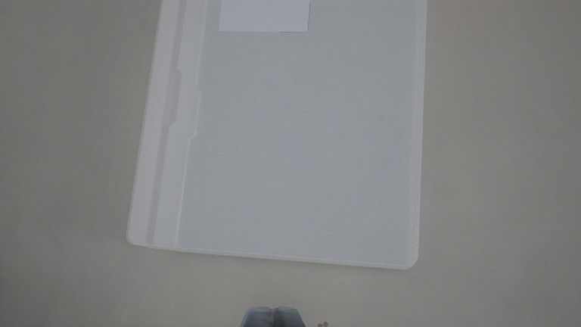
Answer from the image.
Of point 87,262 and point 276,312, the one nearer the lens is point 276,312.
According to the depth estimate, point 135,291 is 20.3 cm from the camera.
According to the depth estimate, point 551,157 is 18.5 cm from the camera.
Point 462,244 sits 18.4 cm from the camera.
